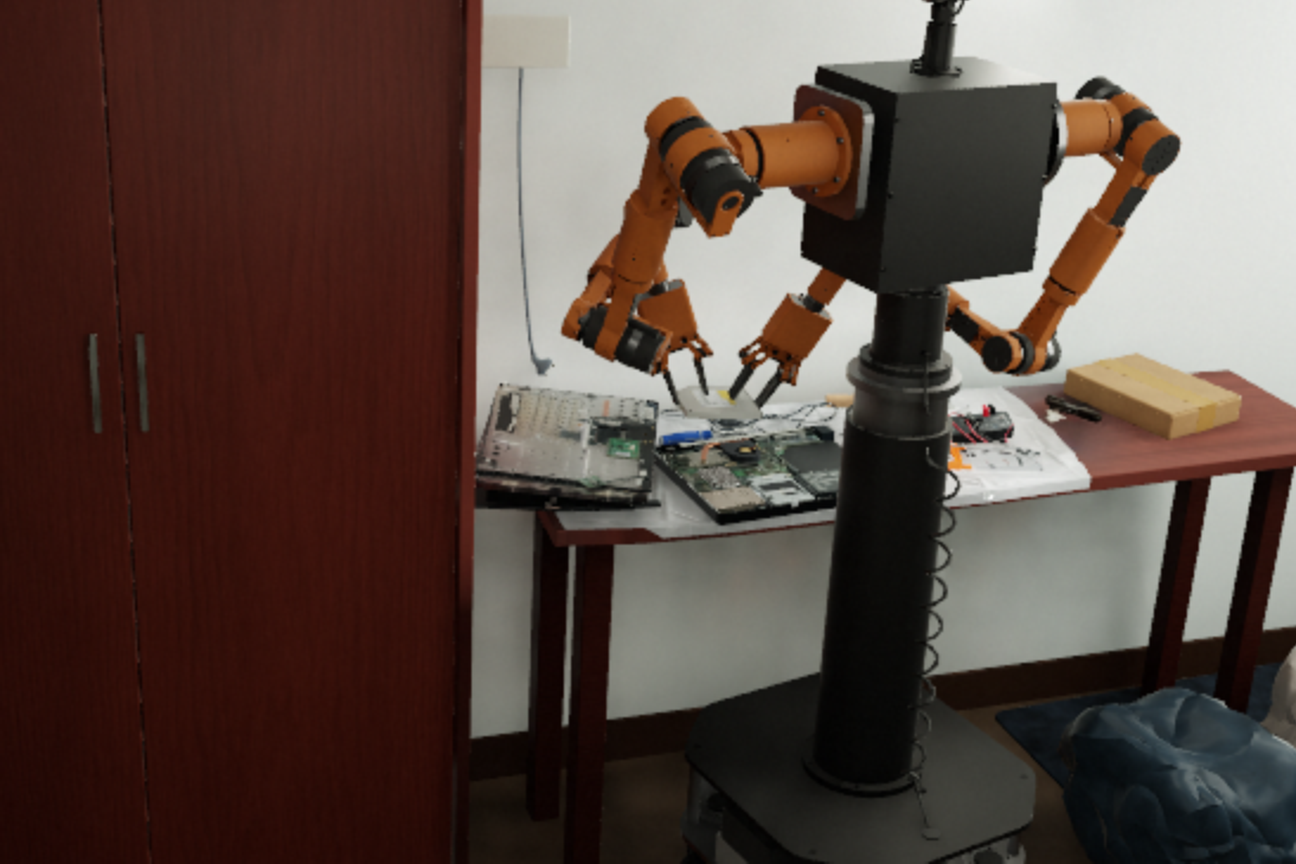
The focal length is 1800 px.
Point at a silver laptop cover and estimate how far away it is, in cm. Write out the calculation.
Position in the image: (527, 434)
Edges: (485, 427), (655, 447)
Size in the image = sqrt((655 - 485)^2 + (447 - 427)^2) = 171 px
Actual size: about 27.3 cm
Distance from the camera = focal length * actual size / size in the image = 1800 * 27.3 / 171 = 287.4 cm
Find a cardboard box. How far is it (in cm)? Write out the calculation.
Position in the image: (1166, 405)
Edges: (1080, 366), (1222, 425)
Size in the image = sqrt((1222 - 1080)^2 + (425 - 366)^2) = 154 px
Actual size: about 28.4 cm
Distance from the camera = focal length * actual size / size in the image = 1800 * 28.4 / 154 = 331.9 cm
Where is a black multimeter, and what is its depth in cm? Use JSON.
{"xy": [965, 432], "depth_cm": 312.6}
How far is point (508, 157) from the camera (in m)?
2.967
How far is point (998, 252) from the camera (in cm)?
247.1
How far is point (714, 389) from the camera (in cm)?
301.2
